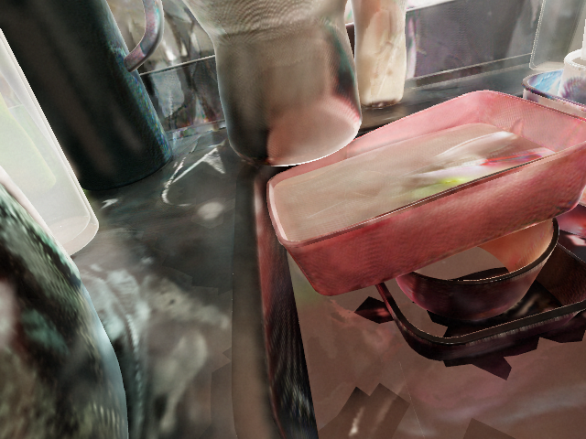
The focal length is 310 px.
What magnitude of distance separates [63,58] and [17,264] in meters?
0.229

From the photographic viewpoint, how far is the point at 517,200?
0.204 meters

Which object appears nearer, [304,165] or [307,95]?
[307,95]

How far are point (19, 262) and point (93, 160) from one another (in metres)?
0.233

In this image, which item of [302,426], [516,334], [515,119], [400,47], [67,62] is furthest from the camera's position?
[400,47]

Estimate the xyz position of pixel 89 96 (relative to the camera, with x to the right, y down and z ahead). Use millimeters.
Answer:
(-170, -103, 262)

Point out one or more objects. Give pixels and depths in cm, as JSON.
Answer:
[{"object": "pink plastic tub", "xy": [364, 233], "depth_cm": 20.1}, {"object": "rounded rectangular container", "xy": [566, 284], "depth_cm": 23.7}, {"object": "round container", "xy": [536, 248], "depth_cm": 24.1}]

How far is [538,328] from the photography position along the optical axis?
218 millimetres

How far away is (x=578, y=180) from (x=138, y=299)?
287mm

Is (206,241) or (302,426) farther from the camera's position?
(206,241)

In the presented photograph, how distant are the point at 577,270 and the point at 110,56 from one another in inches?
15.86

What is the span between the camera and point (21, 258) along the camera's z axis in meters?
0.092

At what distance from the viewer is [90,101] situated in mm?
263

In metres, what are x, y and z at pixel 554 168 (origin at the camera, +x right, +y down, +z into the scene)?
(0.162, -0.031, 0.194)

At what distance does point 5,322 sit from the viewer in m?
0.077

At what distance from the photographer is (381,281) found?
0.228 meters

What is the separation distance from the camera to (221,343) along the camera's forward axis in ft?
0.494

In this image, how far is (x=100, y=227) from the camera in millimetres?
258
